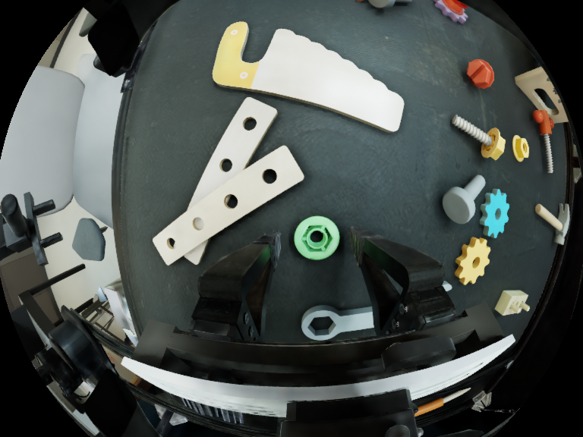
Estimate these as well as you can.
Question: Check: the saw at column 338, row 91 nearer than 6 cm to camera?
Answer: no

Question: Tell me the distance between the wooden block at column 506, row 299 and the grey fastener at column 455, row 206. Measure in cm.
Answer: 20.2

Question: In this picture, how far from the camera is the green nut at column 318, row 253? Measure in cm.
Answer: 15.4

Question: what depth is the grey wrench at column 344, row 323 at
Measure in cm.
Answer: 16.9

